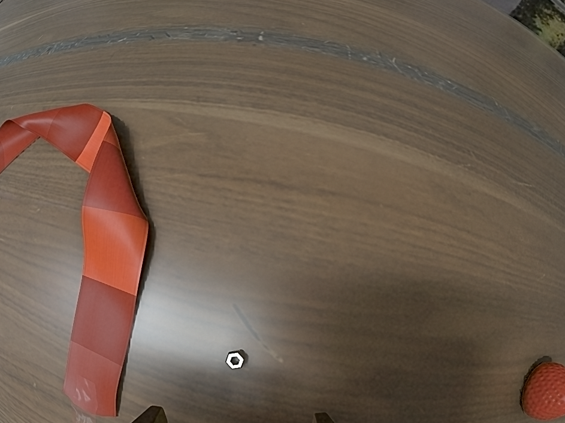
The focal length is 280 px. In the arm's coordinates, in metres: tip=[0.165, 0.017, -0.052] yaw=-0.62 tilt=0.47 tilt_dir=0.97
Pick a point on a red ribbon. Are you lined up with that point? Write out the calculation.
Red ribbon: at (105, 203)
Spot straight below the gripper: (247, 382)
Gap right in the picture ≈ -0.075 m
Gap up in the picture ≈ 0.090 m
Picture right, in the arm's axes = (cos(yaw), sin(yaw)) = (cos(-0.62), sin(-0.62)) = (0.814, -0.581)
Picture up, in the arm's axes = (-sin(yaw), cos(yaw)) = (0.581, 0.814)
Move = gap right × picture right + gap up × picture up = -0.075 × (0.814, -0.581) + 0.090 × (0.581, 0.814) = (-0.009, 0.117) m
Goal = tip + move = (0.165, 0.017) + (-0.009, 0.117) = (0.156, 0.134) m
Distance to move = √((-0.009)² + 0.117²) = 0.117 m
Lined up (within 0.02 m)? 0.117 ≥ 0.02, so no
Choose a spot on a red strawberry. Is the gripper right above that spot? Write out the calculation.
Red strawberry: at (551, 377)
Spot straight below the gripper: (247, 382)
Gap right in the picture ≈ 0.195 m
Gap up in the picture ≈ -0.023 m
Picture right, in the arm's axes = (cos(yaw), sin(yaw)) = (cos(-0.62), sin(-0.62)) = (0.814, -0.581)
Picture up, in the arm's axes = (-sin(yaw), cos(yaw)) = (0.581, 0.814)
Move = gap right × picture right + gap up × picture up = 0.195 × (0.814, -0.581) + (-0.023) × (0.581, 0.814) = (0.145, -0.132) m
Goal = tip + move = (0.165, 0.017) + (0.145, -0.132) = (0.310, -0.115) m
Distance to move = √(0.145² + (-0.132)²) = 0.196 m
Lined up (within 0.02 m)? 0.196 ≥ 0.02, so no
